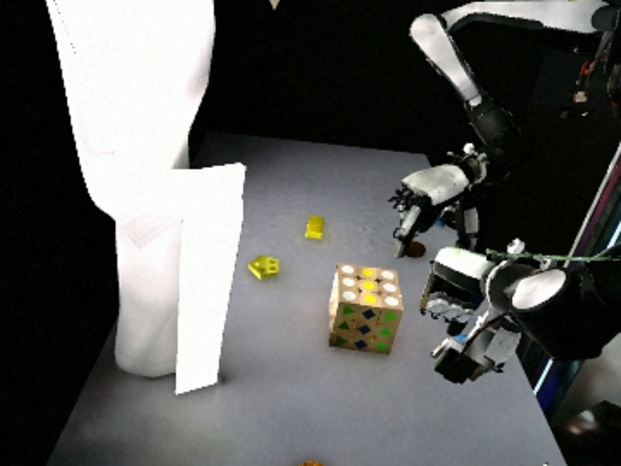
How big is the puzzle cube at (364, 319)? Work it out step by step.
Real size ≈ 12.4 cm
Edges: (360, 351), (371, 267)
Size in pixels = √((371 - 360)² + (351 - 267)²) = 85 px
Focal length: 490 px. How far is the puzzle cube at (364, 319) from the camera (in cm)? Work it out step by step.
Distance from the camera = focal length · real size / size in pixels = 490 · 12.4 / 85 = 71.5 cm
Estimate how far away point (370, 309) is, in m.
0.665
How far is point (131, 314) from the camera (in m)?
0.652
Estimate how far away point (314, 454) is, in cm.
57.1
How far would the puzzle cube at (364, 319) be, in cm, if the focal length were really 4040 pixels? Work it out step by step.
Distance from the camera = focal length · real size / size in pixels = 4040 · 12.4 / 85 = 589.4 cm
